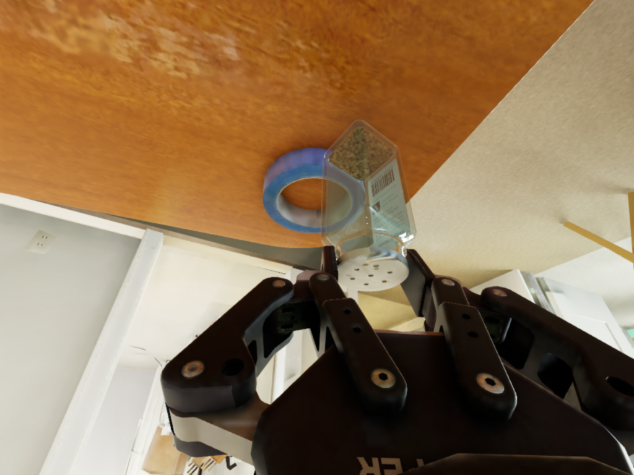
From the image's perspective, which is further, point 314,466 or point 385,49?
point 385,49

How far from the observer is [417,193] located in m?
1.411

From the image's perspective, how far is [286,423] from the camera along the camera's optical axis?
0.063 meters

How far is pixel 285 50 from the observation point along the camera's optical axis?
20.5 centimetres

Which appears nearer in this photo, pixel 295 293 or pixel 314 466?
pixel 314 466

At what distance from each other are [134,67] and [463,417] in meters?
0.283

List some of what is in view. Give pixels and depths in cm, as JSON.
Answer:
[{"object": "blue tape roll", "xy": [309, 224], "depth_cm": 33.4}, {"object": "container", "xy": [372, 175], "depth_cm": 16.1}]

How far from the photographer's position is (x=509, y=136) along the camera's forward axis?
1147 millimetres

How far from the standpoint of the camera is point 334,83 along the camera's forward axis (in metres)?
0.225

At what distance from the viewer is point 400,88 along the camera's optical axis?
0.746 feet

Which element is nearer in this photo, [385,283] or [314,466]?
[314,466]

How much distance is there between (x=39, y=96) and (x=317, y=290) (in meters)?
0.290

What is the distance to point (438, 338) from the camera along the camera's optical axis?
0.093 meters

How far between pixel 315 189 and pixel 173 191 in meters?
0.160

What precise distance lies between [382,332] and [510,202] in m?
1.694

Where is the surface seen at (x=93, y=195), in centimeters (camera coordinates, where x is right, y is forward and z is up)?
(-25.6, 32.7, 4.8)

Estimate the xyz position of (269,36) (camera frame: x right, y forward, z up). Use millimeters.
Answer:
(-33, 198, 139)

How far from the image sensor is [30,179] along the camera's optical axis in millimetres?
307
